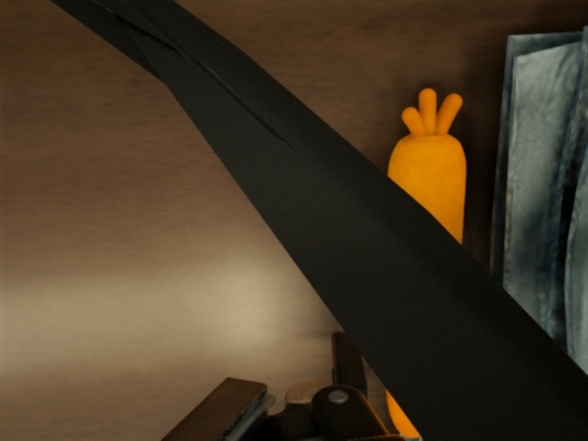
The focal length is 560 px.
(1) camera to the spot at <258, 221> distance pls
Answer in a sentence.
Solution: The camera sees the spot at <258, 221> at a depth of 6.4 inches.
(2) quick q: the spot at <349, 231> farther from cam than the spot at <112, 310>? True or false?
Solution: false
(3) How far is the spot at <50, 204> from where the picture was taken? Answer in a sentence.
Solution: The estimated depth of the spot at <50, 204> from the camera is 6.2 inches.
